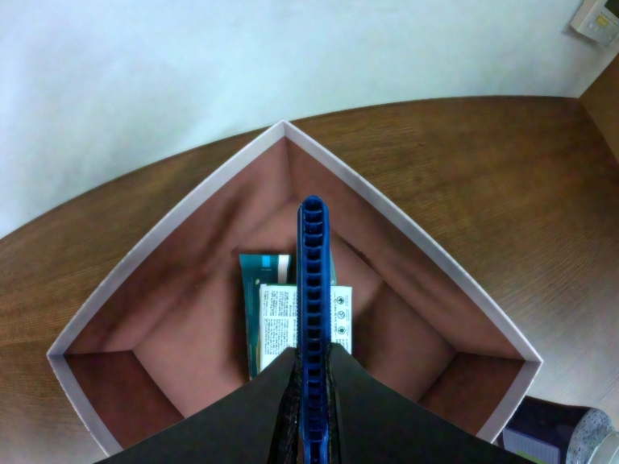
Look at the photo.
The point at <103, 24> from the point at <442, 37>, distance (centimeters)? approximately 25.8cm
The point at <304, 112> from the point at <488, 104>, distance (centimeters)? approximately 23.3cm
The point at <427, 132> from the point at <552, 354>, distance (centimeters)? approximately 25.8cm
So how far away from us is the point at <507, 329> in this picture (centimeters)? approximately 10.7cm
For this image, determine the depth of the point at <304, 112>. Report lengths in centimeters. approximately 24.2cm
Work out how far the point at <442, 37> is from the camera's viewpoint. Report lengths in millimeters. approximately 180mm
